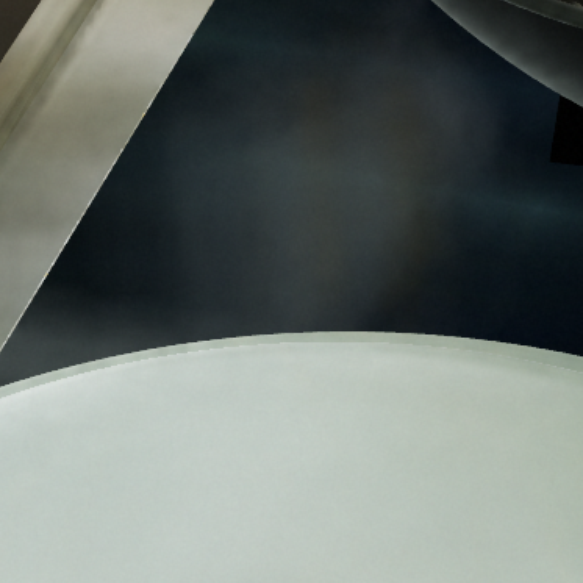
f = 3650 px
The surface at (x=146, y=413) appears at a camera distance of 0.579m.
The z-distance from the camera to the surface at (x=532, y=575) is 0.538m.
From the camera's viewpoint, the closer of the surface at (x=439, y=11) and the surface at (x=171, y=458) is the surface at (x=171, y=458).
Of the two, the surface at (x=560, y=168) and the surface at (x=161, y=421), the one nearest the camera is the surface at (x=161, y=421).
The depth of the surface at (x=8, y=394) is 0.616m.
